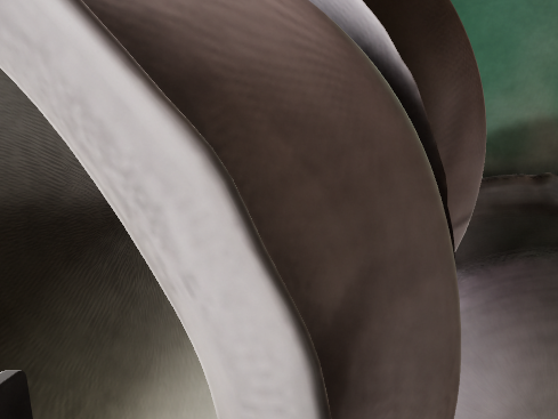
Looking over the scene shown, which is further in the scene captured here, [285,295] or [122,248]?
[122,248]

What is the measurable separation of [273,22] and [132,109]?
5.4 cm

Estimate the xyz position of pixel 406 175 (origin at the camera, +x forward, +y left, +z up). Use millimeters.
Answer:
(132, -23, 6)

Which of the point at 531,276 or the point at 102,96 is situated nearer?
the point at 102,96

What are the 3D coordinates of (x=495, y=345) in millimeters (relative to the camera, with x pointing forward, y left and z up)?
(365, -108, -67)

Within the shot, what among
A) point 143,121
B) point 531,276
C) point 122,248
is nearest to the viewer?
point 143,121

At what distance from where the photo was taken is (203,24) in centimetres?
11.4

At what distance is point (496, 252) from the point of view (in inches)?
14.43

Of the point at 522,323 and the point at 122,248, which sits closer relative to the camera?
the point at 122,248

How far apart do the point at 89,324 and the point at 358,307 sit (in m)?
0.130

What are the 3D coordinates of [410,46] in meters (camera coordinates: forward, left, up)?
(0.200, -0.037, 0.045)

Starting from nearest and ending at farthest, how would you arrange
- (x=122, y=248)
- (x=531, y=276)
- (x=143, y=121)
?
1. (x=143, y=121)
2. (x=122, y=248)
3. (x=531, y=276)

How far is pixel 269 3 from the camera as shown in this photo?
0.128 m

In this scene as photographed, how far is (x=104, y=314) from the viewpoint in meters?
0.225

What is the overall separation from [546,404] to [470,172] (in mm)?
202

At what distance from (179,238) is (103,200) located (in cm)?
13.9

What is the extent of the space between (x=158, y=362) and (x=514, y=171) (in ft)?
0.918

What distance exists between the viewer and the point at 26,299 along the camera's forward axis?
8.95 inches

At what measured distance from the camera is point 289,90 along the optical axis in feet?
0.385

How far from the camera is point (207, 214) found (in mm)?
78

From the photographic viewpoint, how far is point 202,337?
8.6 centimetres

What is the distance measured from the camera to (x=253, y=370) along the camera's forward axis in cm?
8.2
